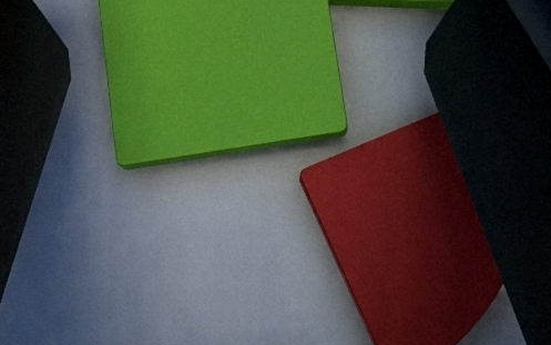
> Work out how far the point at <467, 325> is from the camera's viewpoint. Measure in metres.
approx. 0.124 metres
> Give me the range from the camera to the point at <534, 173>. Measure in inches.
approx. 3.0 inches
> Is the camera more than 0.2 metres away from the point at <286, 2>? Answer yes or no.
no
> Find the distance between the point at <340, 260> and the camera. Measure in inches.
approx. 4.9 inches
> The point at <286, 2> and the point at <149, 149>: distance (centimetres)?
approx. 2.3 centimetres
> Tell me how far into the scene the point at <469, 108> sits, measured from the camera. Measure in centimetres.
approx. 9.1 centimetres
